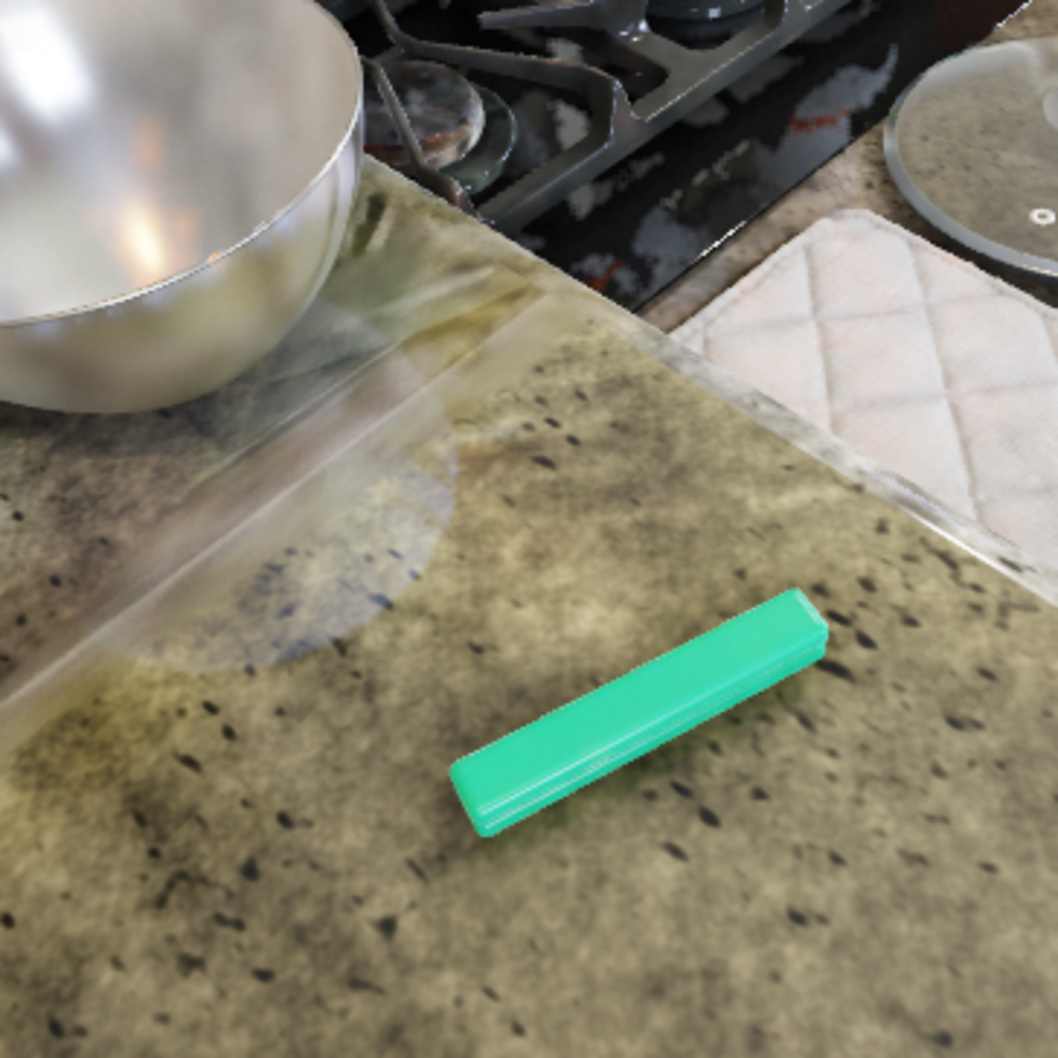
Guess the length of the green bar @ (667, 696).
A. 51 mm
B. 74 mm
Answer: B
How far is the steel mixing bowl @ (167, 199) from me, looking through this camera?
A. 622 mm
B. 296 mm
Answer: B
Confirm or deny: the green bar @ (667, 696) is wider than 40 mm.
A. Yes
B. No
Answer: B
Could you estimate how far the green bar @ (667, 696) is from the camera?
A. 207 mm
B. 108 mm
C. 397 mm
Answer: A
